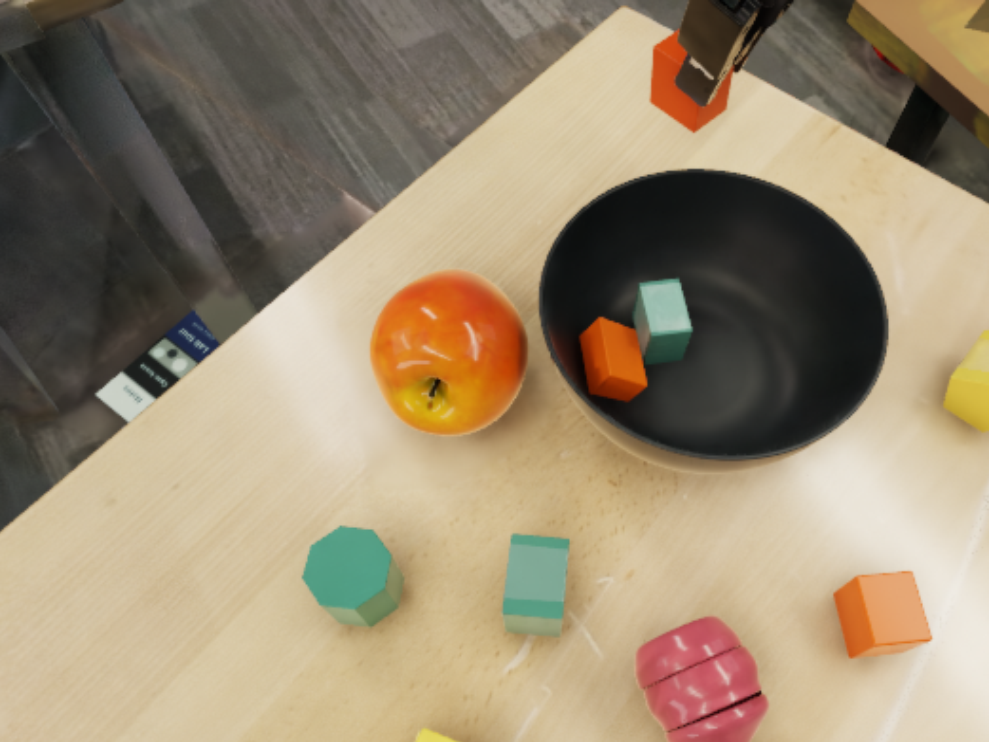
camera proximity the block at (652,319) vs the red-orange block at (872,606): The red-orange block
sensor-to-yellow block at (988,374) distance: 402 mm
grip width for the green octagonal block at (340,574): 37 mm
the fruit at (433,376) est. width: 76 mm
estimated width of the red-orange block at (872,606): 38 mm
